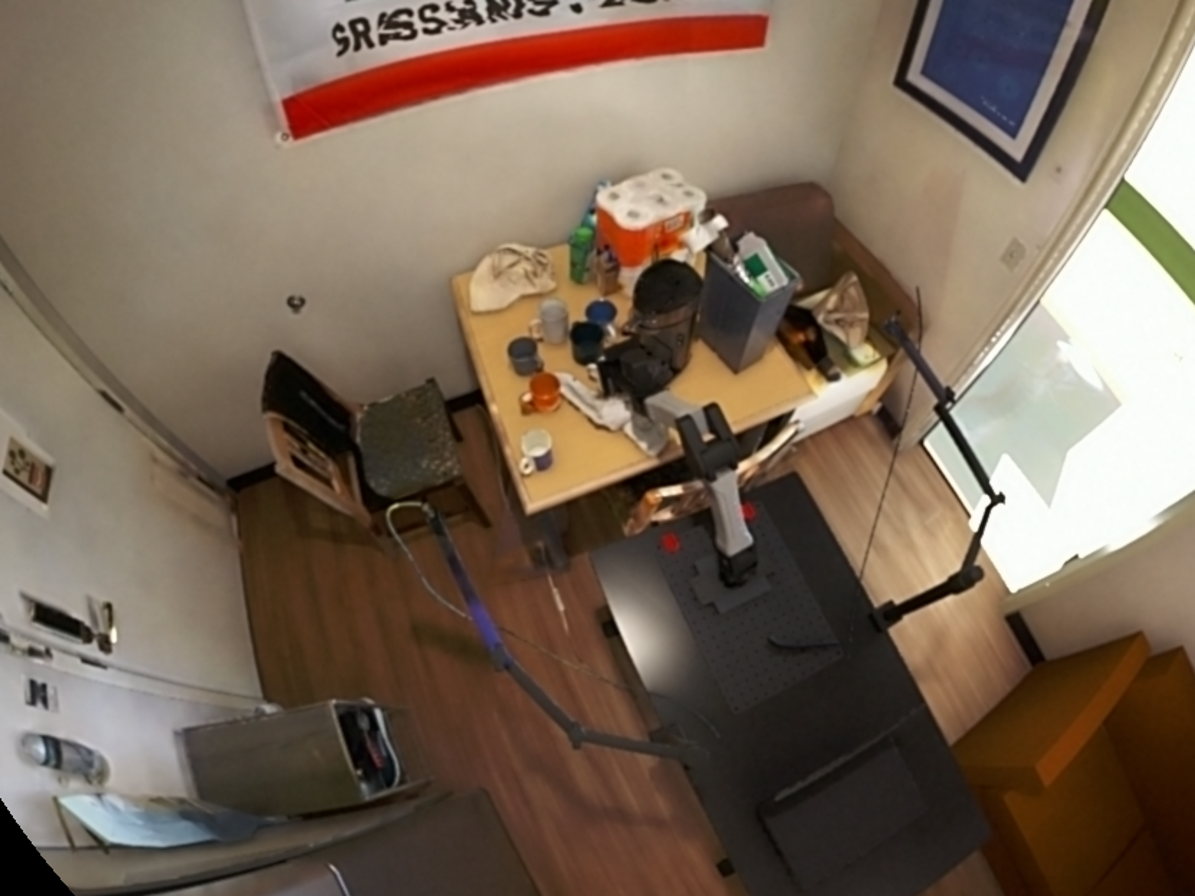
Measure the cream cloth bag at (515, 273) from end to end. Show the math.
Actual span ≈ 27.9 cm
Endpoints: (470, 281), (553, 268)
Span in the image = √((553 - 470)² + (281 - 268)²) = 84 px
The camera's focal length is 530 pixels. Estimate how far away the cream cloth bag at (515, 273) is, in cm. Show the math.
Depth = focal length · actual span / span in the image = 530 · 27.9 / 84 = 176.0 cm
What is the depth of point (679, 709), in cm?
103.1
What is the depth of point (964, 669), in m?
1.739
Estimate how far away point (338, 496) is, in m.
1.423
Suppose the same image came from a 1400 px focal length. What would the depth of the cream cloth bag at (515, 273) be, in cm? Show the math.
Depth = focal length · actual span / span in the image = 1400 · 27.9 / 84 = 465.0 cm
